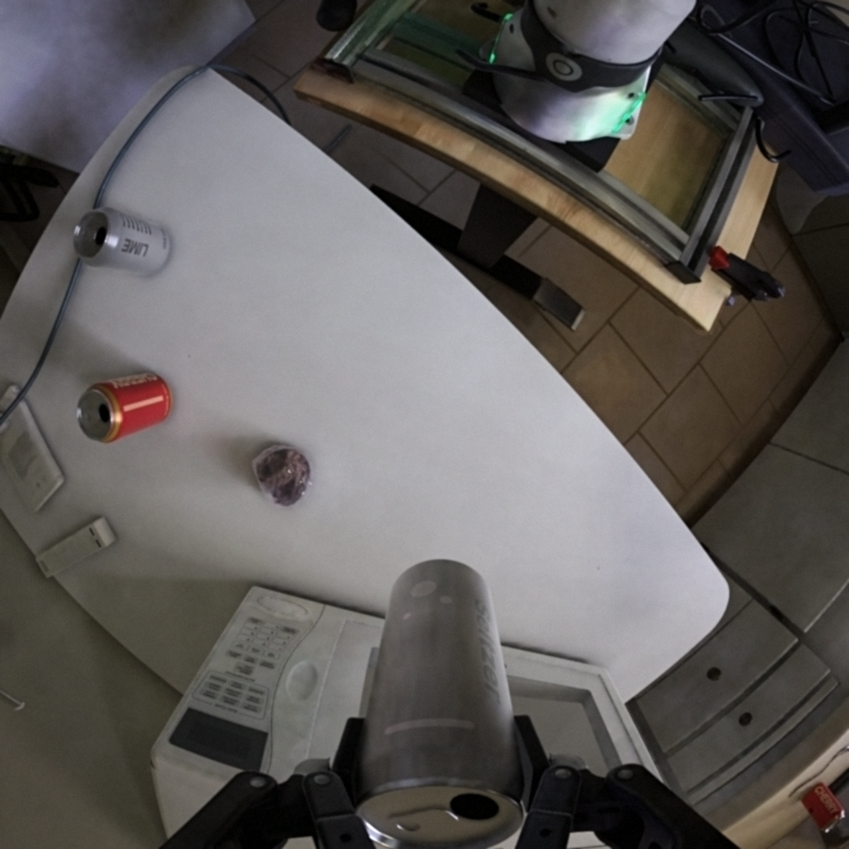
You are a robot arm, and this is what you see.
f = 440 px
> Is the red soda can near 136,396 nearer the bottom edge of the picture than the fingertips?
no
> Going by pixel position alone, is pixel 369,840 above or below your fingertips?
below
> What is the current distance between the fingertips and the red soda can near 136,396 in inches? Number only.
17.3
